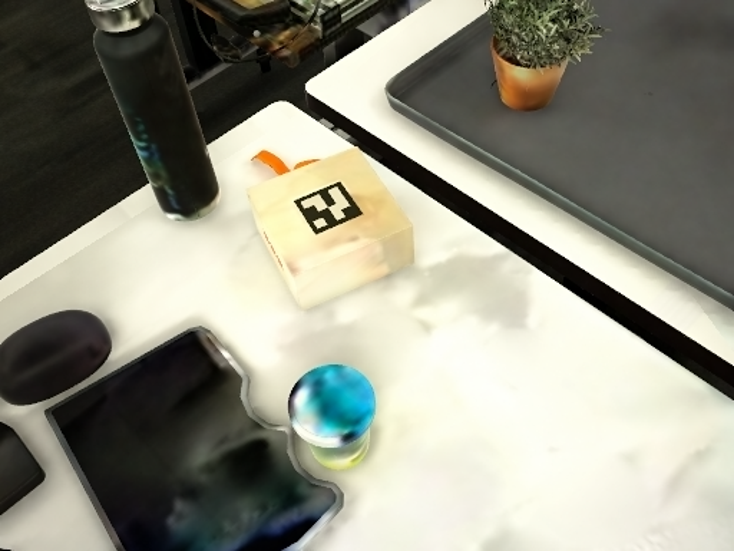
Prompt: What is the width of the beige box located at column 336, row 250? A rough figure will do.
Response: ~14 centimeters

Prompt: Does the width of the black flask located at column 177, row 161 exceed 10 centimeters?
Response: no

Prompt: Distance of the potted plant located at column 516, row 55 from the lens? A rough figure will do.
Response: ~86 centimeters

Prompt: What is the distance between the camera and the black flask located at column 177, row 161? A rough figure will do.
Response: ~81 centimeters

